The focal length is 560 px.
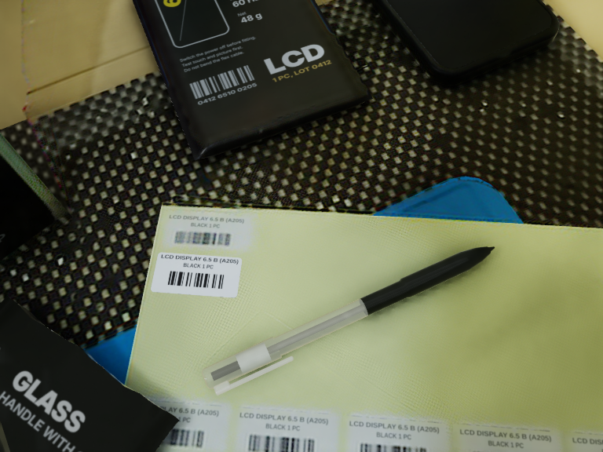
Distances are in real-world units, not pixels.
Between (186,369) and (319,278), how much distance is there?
0.065 metres

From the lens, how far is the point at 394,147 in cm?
26.8

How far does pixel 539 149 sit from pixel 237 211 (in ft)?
0.477

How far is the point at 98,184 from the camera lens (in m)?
0.260

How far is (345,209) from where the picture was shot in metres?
0.254

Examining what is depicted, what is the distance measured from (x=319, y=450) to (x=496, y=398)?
70 millimetres

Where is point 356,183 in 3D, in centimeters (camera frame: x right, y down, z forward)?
(2.6, -2.0, 25.9)

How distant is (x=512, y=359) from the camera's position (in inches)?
8.67

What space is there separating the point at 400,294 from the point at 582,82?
155 millimetres

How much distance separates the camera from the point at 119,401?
0.207m

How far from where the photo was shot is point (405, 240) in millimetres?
243

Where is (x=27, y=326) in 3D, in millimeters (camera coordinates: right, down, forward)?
(-106, 39, 218)

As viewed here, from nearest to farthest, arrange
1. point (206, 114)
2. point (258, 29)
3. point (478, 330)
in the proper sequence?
1. point (478, 330)
2. point (206, 114)
3. point (258, 29)

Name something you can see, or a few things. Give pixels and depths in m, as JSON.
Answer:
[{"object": "white barcode label", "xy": [221, 270], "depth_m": 0.237}, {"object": "pen", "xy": [259, 354], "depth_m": 0.213}, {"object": "blue mat", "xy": [460, 204], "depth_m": 0.251}]

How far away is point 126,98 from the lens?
282 mm

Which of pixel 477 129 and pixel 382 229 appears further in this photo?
pixel 477 129

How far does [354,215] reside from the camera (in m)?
0.248

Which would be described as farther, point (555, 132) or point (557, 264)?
point (555, 132)
